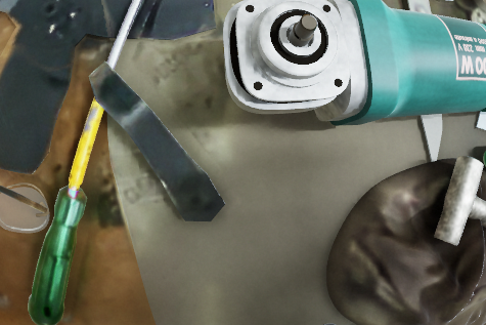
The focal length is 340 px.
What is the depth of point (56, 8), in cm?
23.5
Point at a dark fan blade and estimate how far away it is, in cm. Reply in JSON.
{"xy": [6, 107], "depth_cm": 23.0}
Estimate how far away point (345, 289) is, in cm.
22.3
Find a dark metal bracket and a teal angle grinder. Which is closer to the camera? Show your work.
Dark metal bracket: pixel (117, 92), depth: about 21.5 cm
Teal angle grinder: pixel (415, 58), depth: about 16.1 cm
Compare the depths: 16.1 < 21.5
Answer: teal angle grinder
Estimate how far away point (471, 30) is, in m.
0.168
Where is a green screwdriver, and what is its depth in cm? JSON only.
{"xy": [55, 285], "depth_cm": 21.1}
